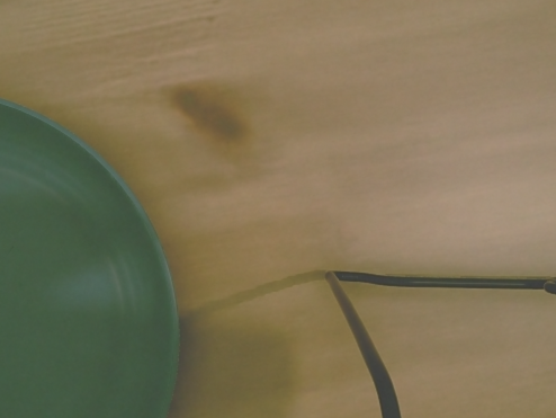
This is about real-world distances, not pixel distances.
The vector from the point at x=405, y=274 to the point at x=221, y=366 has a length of 9.1 centimeters.
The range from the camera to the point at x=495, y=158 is 26.6 centimeters.
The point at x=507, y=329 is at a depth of 26.5 centimeters.
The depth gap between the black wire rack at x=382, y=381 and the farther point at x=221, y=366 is 11.7 centimeters.
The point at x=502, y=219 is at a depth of 26.6 centimeters.
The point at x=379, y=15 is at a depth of 26.5 centimeters.
